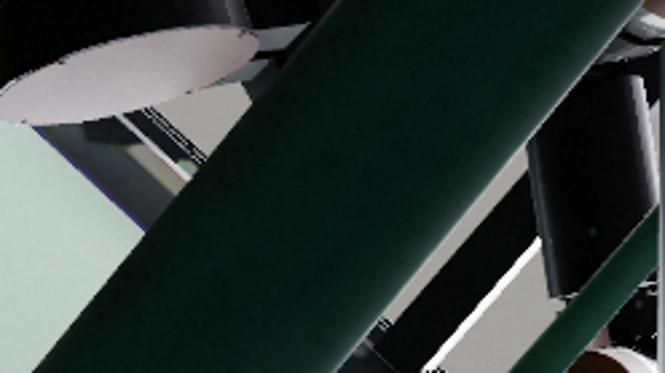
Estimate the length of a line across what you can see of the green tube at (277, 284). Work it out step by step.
True span ≈ 1.9 cm
Opposite edges: (173, 198), (353, 348)
Span in pixels = sqrt((353 - 173)^2 + (348 - 198)^2) = 234 px
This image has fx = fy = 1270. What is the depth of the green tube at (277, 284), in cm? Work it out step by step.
Depth = focal length * true span / span in pixels = 1270 * 1.9 / 234 = 10.3 cm
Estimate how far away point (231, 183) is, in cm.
10.0
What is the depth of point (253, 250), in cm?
9.8
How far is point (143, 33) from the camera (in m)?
0.51
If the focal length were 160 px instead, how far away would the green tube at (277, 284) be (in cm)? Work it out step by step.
Depth = focal length * true span / span in pixels = 160 * 1.9 / 234 = 1.3 cm
